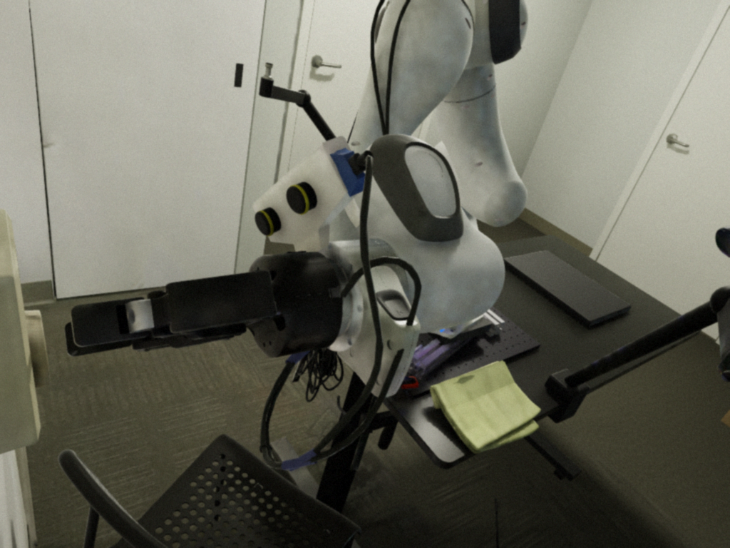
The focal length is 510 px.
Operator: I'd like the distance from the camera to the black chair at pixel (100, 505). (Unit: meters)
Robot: 0.7
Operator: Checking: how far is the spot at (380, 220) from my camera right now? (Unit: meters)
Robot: 0.4
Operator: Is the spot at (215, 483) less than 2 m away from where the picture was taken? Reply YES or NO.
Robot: YES
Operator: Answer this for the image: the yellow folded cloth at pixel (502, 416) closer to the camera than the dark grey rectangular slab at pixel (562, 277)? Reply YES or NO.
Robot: YES
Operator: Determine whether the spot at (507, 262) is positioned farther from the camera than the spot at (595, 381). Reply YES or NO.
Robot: YES
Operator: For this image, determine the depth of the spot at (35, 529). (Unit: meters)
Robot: 1.3
